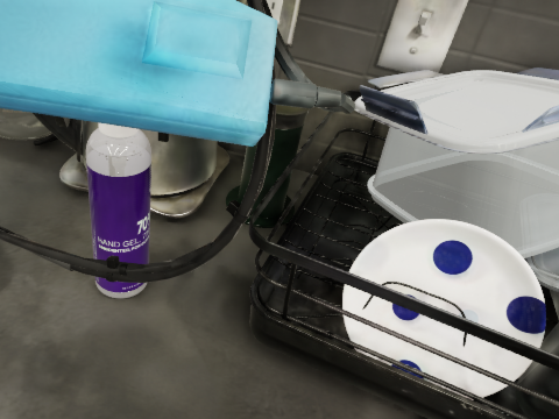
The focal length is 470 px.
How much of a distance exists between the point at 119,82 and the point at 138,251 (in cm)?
26.9

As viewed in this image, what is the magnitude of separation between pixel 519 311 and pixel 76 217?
40.8 centimetres

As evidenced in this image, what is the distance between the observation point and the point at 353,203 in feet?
1.86

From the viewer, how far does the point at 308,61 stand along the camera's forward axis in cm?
54.8

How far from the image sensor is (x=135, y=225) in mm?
360

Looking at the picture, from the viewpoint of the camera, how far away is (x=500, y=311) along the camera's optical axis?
0.35 metres

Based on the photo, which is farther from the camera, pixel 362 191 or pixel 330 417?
pixel 362 191

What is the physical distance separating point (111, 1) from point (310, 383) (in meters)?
0.32

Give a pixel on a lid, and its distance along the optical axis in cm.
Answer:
(545, 107), 39.9 cm

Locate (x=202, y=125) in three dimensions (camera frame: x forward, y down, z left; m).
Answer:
(0.137, -0.025, 0.023)

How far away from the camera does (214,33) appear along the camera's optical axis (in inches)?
5.18

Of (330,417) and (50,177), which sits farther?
(50,177)

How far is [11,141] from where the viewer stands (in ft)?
1.84

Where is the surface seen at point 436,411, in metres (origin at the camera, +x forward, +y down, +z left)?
(0.355, 0.148, -0.115)

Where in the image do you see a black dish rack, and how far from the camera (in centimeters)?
[316, 328], 36.4 centimeters

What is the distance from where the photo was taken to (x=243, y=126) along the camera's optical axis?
13.7cm

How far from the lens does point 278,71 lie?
0.56 m

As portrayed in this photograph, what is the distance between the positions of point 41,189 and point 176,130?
0.42 metres

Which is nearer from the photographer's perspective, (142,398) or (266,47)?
(266,47)
